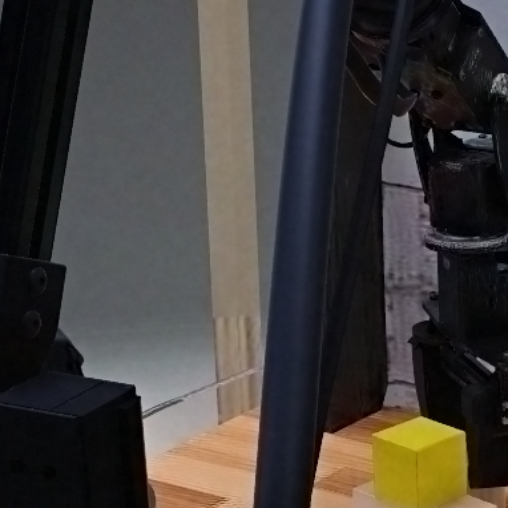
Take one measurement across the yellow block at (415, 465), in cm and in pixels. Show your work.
True size ≈ 3.9 cm
Endpoints: (374, 465), (466, 465)
Size in the image = 466 - 374 = 92 px
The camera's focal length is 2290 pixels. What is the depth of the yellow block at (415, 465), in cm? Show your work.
Distance from the camera = focal length × true size / size in the image = 2290 × 3.9 / 92 = 97.1 cm
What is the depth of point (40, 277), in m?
0.739
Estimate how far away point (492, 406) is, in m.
1.006
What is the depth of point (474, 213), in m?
1.004
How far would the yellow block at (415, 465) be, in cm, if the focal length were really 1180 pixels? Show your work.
Distance from the camera = focal length × true size / size in the image = 1180 × 3.9 / 92 = 50.0 cm
